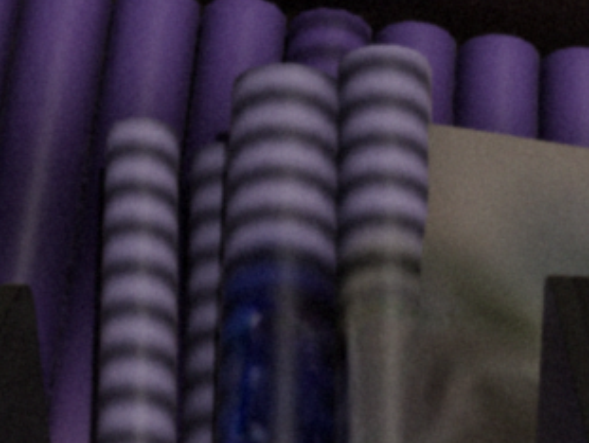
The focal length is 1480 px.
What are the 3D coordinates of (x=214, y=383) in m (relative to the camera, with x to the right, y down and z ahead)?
(-0.011, 0.023, 0.208)

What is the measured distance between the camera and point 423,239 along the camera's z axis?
8.19 inches

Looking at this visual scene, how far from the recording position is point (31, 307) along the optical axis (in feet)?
0.437

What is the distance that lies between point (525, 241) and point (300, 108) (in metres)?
0.038

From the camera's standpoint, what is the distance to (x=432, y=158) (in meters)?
0.215

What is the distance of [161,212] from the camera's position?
0.703 ft

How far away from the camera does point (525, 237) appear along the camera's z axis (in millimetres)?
210

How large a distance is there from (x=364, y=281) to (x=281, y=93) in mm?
31

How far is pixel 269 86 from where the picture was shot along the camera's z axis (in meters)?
0.215

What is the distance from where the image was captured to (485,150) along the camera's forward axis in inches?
8.49

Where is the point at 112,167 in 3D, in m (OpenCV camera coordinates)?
(-0.027, -0.008, 0.218)

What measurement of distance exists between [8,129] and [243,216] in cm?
4.6

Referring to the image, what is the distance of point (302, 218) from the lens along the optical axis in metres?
0.207

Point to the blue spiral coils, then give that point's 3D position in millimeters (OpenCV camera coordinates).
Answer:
(324, 301), at (4, 11, 205)
